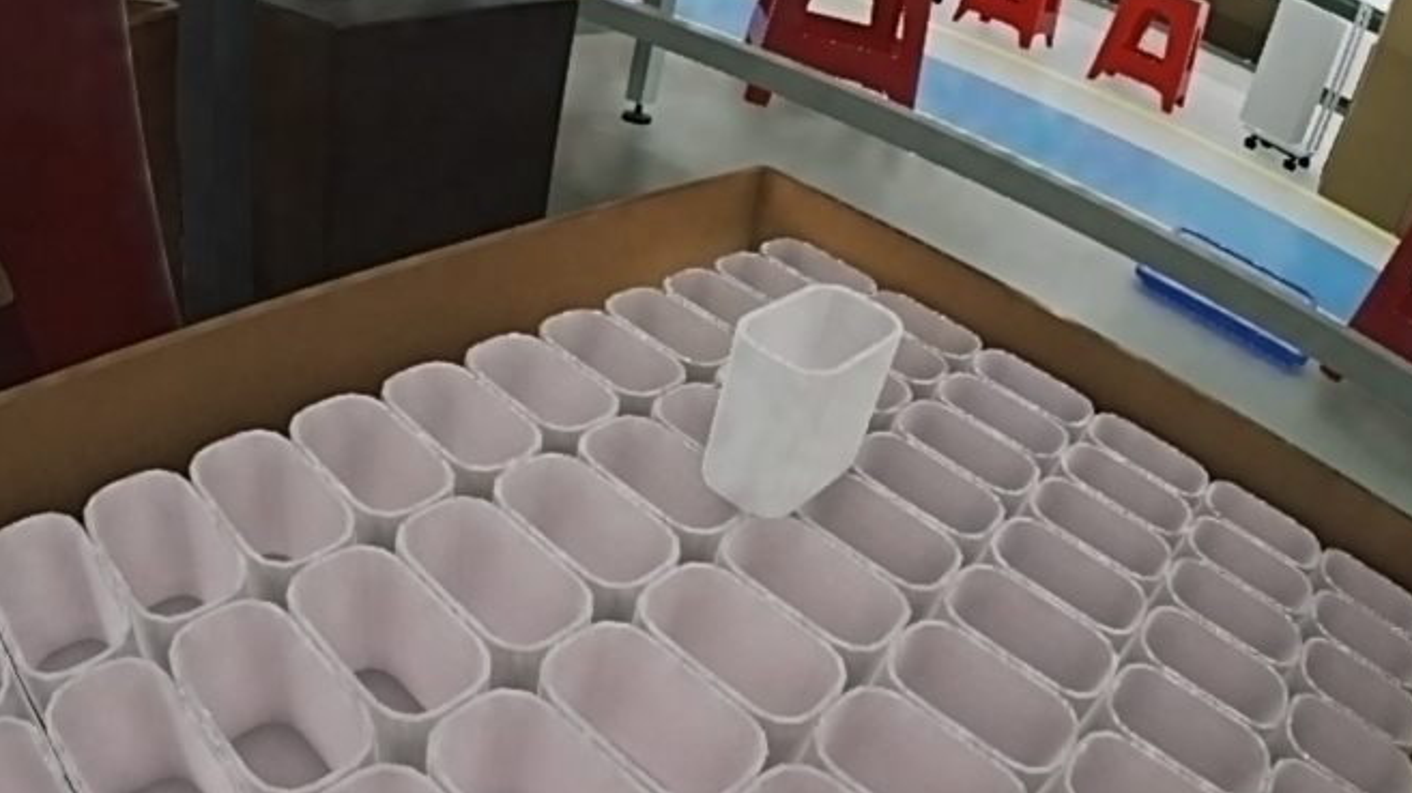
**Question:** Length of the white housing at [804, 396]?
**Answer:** ~6.3 cm.

